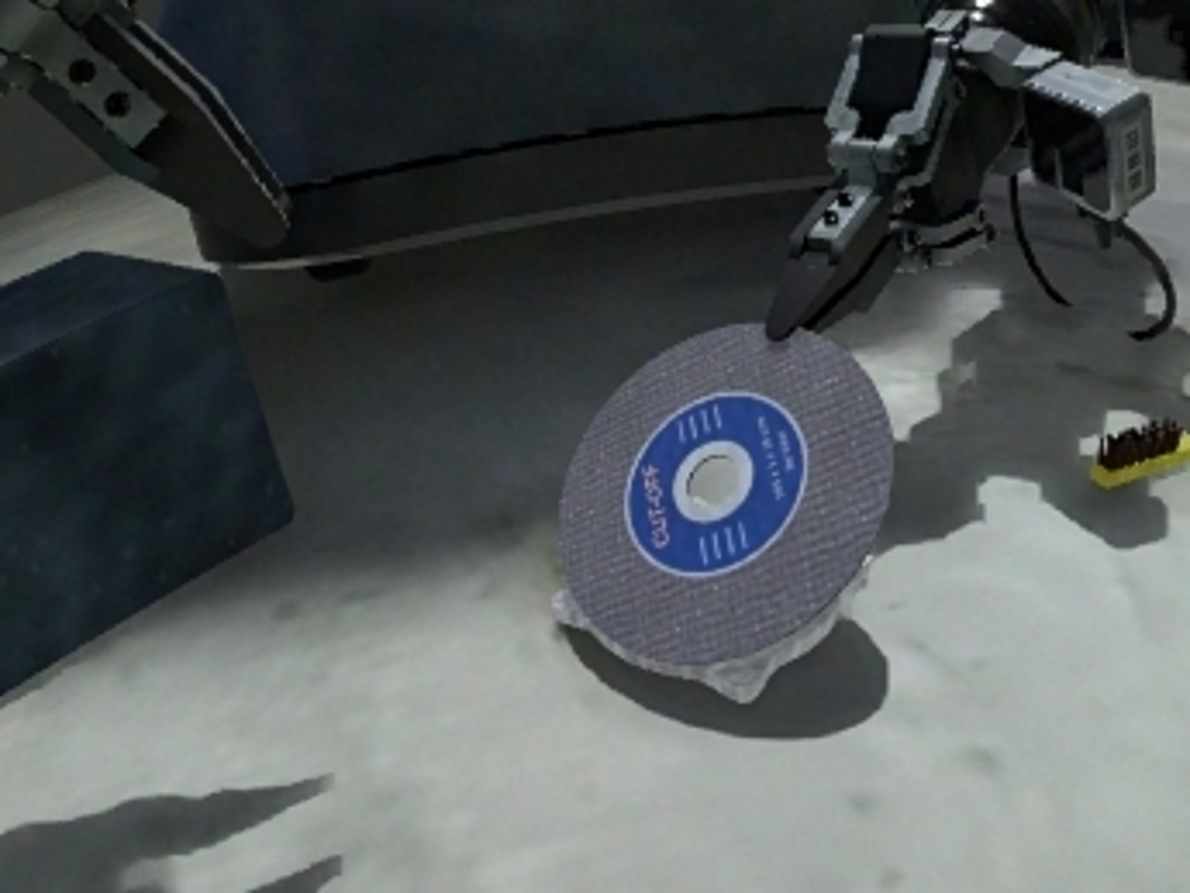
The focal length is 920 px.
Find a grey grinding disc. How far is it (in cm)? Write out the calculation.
Location: (753, 591)
Opposite edges: (593, 627), (858, 362)
Size in the image = sqrt((858 - 593)**2 + (627 - 362)**2) = 375 px
True size ~ 10.4 cm
Depth = focal length * true size / size in the image = 920 * 10.4 / 375 = 25.5 cm
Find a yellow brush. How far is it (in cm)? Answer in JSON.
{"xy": [1133, 460], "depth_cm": 29.5}
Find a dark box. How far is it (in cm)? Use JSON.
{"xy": [81, 432], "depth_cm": 29.3}
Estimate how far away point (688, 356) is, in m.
0.274
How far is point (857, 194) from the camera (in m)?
0.259
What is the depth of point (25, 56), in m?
0.135
